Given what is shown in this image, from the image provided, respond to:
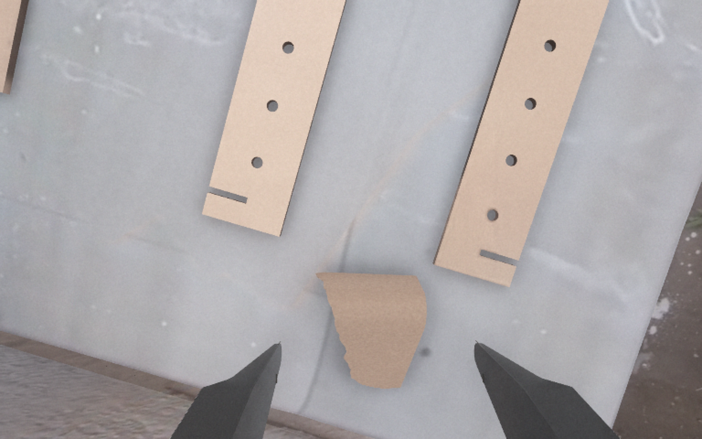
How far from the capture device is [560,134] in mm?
145

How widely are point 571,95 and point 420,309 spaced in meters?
0.11

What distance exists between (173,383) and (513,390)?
0.61m

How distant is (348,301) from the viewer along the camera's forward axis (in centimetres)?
13.0

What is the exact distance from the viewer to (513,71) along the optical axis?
143 mm

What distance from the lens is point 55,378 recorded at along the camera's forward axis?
491 millimetres

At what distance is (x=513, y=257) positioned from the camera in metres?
0.15

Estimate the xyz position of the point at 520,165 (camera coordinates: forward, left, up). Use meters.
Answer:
(0.146, -0.072, 0.023)

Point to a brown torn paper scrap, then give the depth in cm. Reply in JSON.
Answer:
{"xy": [375, 359], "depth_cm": 14.2}

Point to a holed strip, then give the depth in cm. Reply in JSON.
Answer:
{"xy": [522, 139], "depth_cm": 14.5}

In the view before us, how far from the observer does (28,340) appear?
0.54 metres

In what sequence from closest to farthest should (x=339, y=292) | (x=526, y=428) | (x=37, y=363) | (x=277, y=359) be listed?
(x=526, y=428) → (x=277, y=359) → (x=339, y=292) → (x=37, y=363)

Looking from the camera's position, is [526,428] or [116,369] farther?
[116,369]

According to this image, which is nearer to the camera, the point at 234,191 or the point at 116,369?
the point at 234,191

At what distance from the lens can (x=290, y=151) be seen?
14.6 centimetres

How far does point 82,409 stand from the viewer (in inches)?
17.98

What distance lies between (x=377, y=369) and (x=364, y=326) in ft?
0.10

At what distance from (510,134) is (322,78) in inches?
3.23

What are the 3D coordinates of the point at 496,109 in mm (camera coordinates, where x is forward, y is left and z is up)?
(144, -61, 46)
